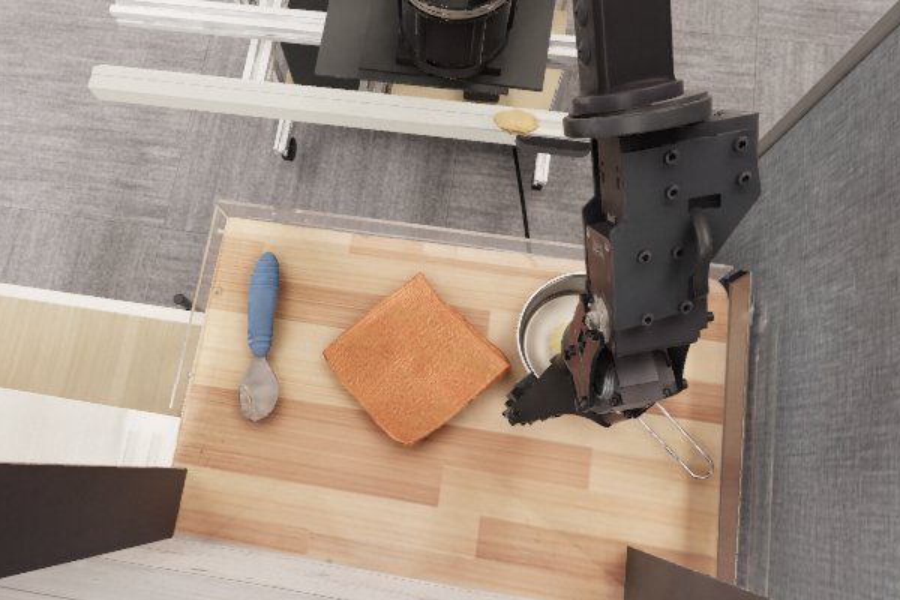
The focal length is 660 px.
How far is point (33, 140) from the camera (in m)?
1.25
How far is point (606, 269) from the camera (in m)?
0.24
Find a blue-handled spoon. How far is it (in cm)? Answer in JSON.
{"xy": [263, 282], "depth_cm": 50.0}
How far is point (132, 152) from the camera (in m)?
1.23
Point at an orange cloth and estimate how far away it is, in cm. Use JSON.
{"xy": [398, 381], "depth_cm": 48.0}
